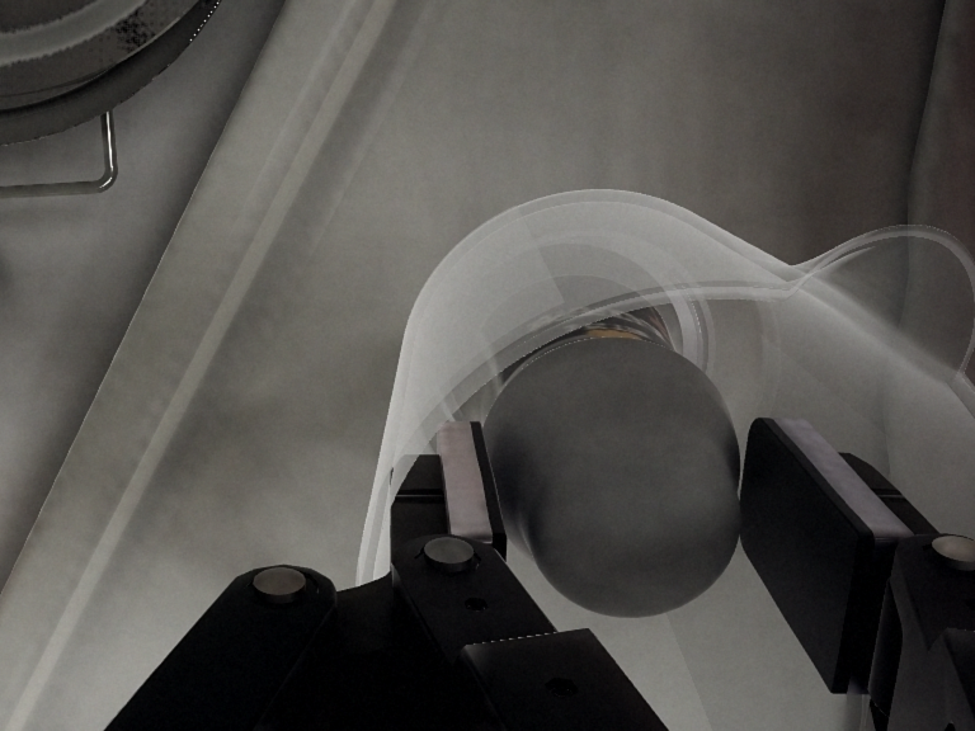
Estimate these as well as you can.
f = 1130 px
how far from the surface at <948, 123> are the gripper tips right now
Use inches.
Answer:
About 3.7 inches from the surface at <948, 123>.
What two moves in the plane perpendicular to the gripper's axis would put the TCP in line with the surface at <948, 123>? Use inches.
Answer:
It's 2.5 inches right and 1.8 inches up.
